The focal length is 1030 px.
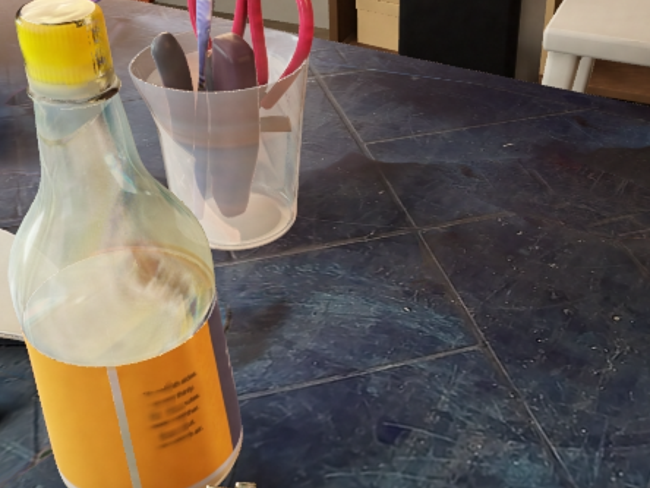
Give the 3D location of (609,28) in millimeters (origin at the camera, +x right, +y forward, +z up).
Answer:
(440, 1580, 333)

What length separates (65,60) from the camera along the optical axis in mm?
396

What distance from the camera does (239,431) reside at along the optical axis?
20.46 inches

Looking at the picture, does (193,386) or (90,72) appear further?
(193,386)

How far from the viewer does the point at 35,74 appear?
40.3 cm

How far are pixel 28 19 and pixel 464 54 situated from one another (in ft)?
2.96

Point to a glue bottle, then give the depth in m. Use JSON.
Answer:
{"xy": [119, 441], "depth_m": 0.464}

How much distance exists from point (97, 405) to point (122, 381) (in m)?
0.02

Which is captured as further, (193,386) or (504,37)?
(504,37)

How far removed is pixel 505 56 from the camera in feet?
4.00

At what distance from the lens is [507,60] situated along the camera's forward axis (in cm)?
122.2

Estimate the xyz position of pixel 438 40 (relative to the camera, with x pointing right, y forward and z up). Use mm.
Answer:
(137, 1242, 245)

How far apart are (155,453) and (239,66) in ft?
0.81

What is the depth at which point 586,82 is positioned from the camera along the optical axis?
6.268 feet

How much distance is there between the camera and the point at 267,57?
26.47 inches

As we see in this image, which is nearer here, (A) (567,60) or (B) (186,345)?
(B) (186,345)

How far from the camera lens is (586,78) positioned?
1903mm

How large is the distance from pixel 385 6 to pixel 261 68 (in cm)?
169.3
